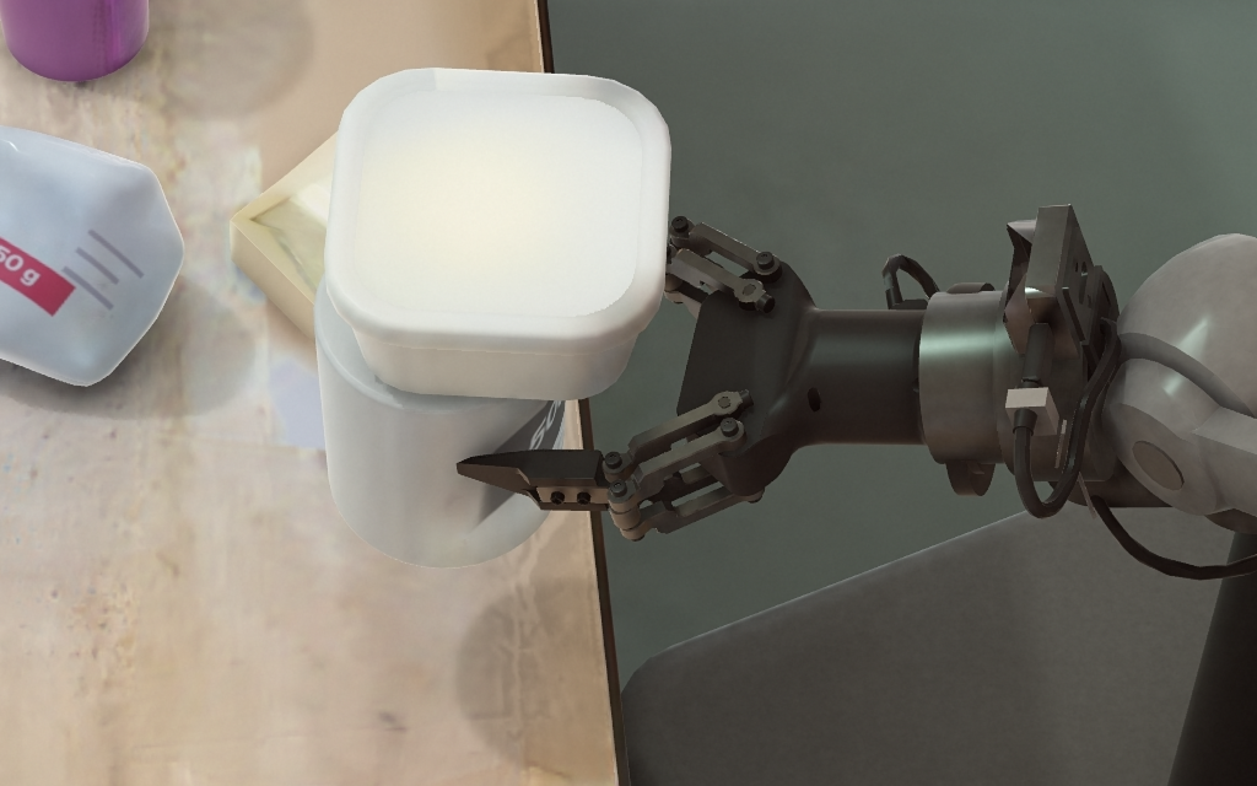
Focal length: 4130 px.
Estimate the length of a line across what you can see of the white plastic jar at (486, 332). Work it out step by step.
Physical size ~ 19.5 cm
Edges: (475, 564), (500, 71)
Size in pixels = sqrt((500 - 475)**2 + (564 - 71)**2) = 494 px
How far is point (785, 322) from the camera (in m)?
1.517
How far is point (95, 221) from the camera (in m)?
1.676
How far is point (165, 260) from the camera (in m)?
1.711
